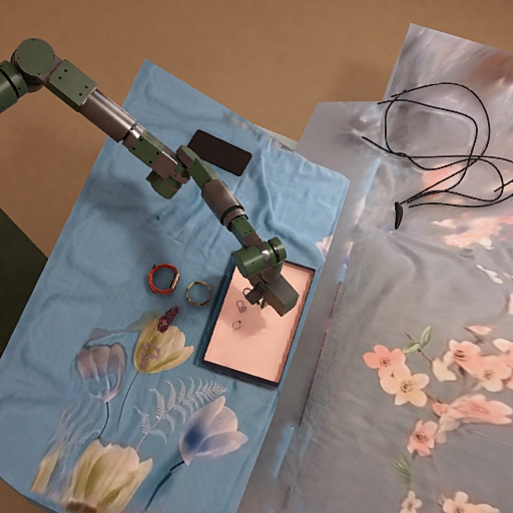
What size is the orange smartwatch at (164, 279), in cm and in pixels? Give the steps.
Physical size ≈ 7.4 cm
Opposite edges: (148, 279), (179, 279)
Size in the image = 179 - 148 = 31 px
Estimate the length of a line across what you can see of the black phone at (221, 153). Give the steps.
Physical size ≈ 16.5 cm
Opposite edges: (190, 139), (247, 166)
Size in the image = sqrt((247 - 190)^2 + (166 - 139)^2) = 63 px
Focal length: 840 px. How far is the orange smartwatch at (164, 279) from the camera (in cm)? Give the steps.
Distance = focal length * physical size / size in the image = 840 * 7.4 / 31 = 200.5 cm
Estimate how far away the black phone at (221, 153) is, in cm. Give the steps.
Distance = focal length * physical size / size in the image = 840 * 16.5 / 63 = 220.0 cm
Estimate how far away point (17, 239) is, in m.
2.562
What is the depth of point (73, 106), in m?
1.835
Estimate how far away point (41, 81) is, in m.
1.814
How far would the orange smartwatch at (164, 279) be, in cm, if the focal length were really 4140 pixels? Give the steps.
Distance = focal length * physical size / size in the image = 4140 * 7.4 / 31 = 988.3 cm
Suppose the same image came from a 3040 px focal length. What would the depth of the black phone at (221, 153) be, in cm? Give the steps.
Distance = focal length * physical size / size in the image = 3040 * 16.5 / 63 = 796.2 cm
